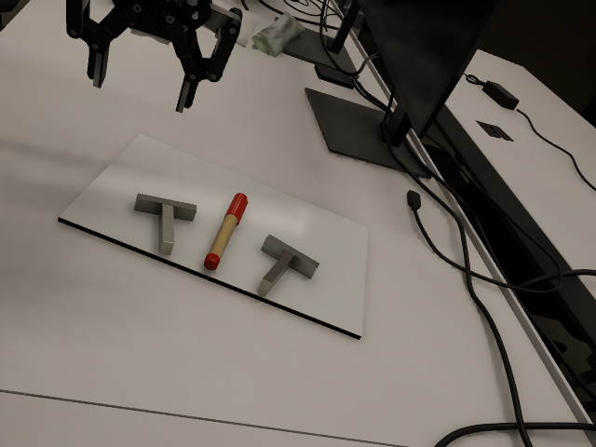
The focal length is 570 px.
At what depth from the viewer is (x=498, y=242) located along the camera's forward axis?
4.539ft

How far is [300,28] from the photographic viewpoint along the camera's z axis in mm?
1269

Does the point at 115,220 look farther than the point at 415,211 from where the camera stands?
No

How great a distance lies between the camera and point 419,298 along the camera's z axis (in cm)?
64.0

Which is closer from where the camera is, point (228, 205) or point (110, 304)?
point (110, 304)

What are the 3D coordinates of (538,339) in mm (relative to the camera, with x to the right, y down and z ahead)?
(272, 131, 645)

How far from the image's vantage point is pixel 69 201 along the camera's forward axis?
1.790 ft

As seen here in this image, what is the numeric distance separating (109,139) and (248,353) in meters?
0.329

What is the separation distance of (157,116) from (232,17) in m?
0.317

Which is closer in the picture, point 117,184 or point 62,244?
point 62,244

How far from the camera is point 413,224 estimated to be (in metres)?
0.778

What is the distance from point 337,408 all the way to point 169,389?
0.138 meters

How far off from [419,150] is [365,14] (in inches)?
10.75

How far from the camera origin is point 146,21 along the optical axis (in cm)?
45.8

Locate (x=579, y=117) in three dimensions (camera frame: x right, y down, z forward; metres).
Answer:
(0.894, -0.336, 1.808)

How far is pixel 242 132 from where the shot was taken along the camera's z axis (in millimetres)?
807

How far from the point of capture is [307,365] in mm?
491
